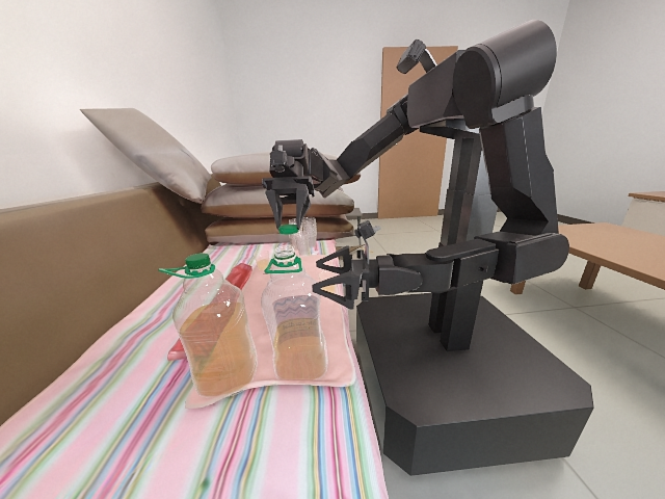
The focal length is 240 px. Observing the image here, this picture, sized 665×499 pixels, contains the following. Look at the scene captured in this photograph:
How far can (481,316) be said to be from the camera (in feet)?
3.324

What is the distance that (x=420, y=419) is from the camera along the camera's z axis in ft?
2.078

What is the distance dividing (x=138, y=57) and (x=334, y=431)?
1.978 m

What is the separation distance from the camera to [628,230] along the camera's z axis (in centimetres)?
140.1

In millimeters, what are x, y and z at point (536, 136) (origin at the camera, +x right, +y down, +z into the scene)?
(372, -205, 444)

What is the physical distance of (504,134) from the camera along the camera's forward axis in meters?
0.443

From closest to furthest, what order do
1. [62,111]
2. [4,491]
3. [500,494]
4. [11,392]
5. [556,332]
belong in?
[4,491]
[11,392]
[500,494]
[62,111]
[556,332]

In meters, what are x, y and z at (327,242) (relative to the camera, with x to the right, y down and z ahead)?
(-0.026, -0.037, 1.336)

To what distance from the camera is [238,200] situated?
1.246m

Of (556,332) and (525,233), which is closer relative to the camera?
(525,233)

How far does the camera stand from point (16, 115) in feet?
2.534

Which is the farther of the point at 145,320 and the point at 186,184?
the point at 186,184

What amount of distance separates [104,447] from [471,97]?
89.9 centimetres

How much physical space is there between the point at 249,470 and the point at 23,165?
3.727ft

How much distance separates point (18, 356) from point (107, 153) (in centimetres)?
95.6

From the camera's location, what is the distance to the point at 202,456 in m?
0.400

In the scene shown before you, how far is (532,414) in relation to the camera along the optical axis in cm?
63.6

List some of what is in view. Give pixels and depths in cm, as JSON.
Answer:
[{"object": "clear bottle", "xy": [216, 333], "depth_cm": 44.4}, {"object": "grey pillow", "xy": [185, 180], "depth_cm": 108.7}]
